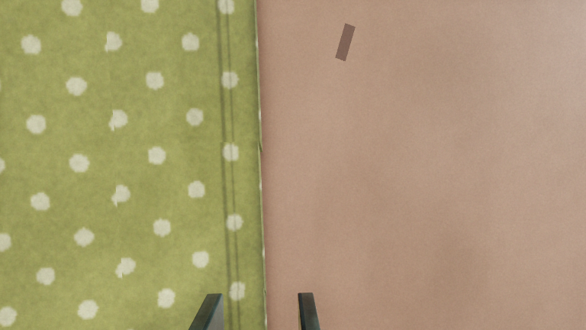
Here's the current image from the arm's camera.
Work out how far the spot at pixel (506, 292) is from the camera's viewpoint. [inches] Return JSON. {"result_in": 8.3}
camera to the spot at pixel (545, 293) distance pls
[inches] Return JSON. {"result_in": 8.5}
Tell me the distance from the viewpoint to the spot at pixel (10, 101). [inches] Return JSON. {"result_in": 6.2}
